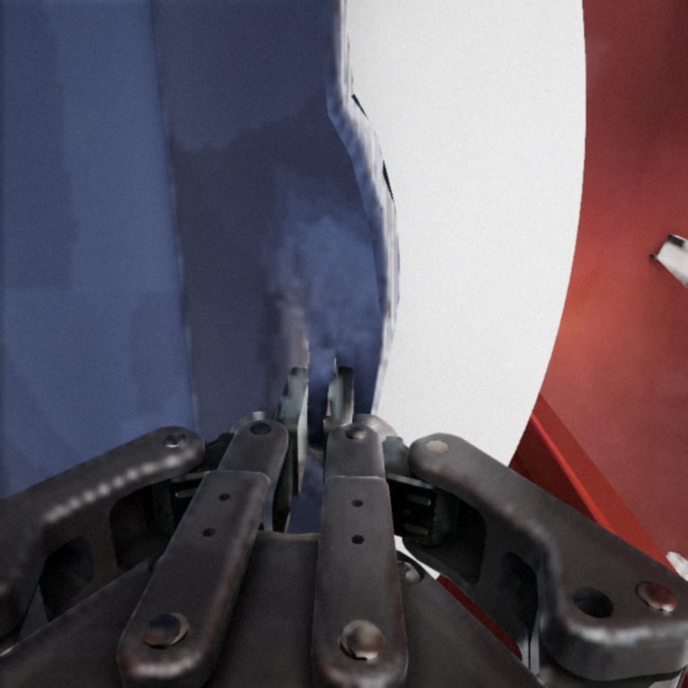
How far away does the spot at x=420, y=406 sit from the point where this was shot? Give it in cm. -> 27.2 centimetres
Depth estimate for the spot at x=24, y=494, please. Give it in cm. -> 10.0 centimetres
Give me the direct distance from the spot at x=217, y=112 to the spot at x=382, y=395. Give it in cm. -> 15.0 centimetres
